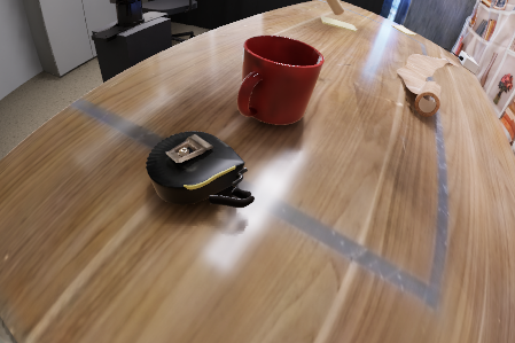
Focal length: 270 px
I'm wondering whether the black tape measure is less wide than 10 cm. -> yes
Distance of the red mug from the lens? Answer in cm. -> 25.6
